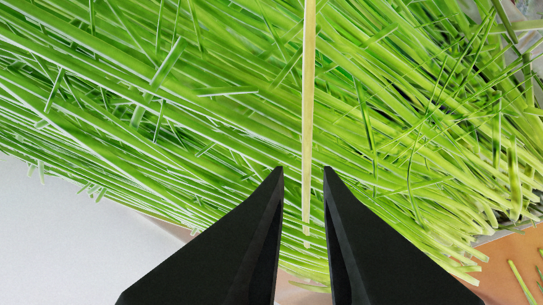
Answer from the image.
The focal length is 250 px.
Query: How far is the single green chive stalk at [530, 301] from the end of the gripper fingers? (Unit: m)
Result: 0.417 metres.
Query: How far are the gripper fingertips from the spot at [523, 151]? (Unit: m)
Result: 0.125 metres.
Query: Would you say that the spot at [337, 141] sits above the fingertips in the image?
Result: Yes.
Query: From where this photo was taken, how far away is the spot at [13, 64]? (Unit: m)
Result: 0.103 metres.
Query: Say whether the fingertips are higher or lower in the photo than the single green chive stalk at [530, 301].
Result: Higher.
